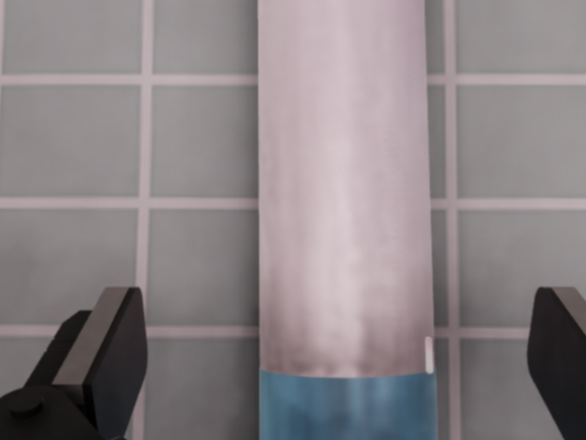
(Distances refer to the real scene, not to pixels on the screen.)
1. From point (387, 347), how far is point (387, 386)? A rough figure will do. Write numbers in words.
one centimetre
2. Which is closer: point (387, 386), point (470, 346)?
point (387, 386)
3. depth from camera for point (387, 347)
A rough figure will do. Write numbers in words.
sixteen centimetres
